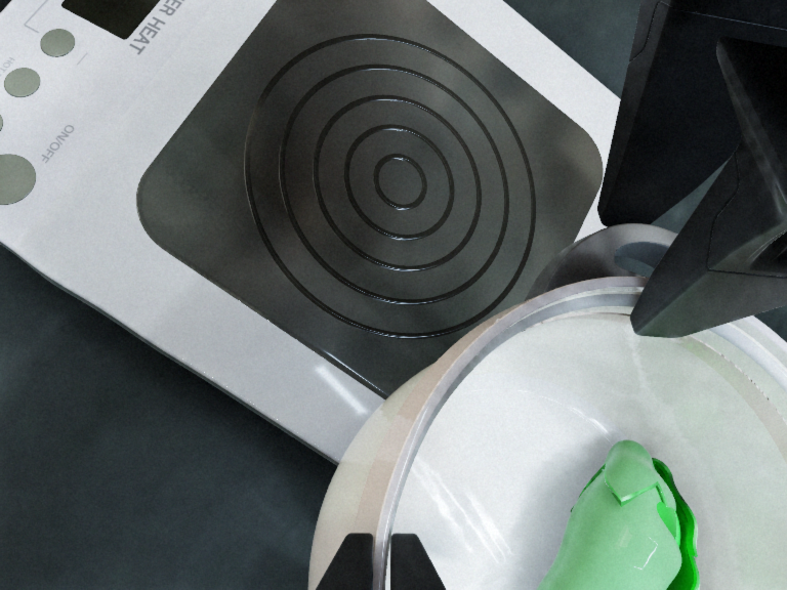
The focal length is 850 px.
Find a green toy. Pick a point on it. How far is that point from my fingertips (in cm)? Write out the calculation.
Where the fingertips would meet: pixel (378, 556), depth ≈ 13.5 cm
Green toy: pixel (645, 541), depth ≈ 18.4 cm
Forward = object depth - fingertip depth = 18.4 - 13.5 = 4.9 cm
Right of the fingertips ≈ 5.7 cm
Down from the fingertips ≈ 1.2 cm
Straight-line distance = √(forward² + right² + down²) = √(4.9² + 5.7² + 1.2²) = 7.6 cm
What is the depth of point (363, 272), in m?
0.23
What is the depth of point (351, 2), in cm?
25.0
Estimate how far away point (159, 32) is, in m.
0.23
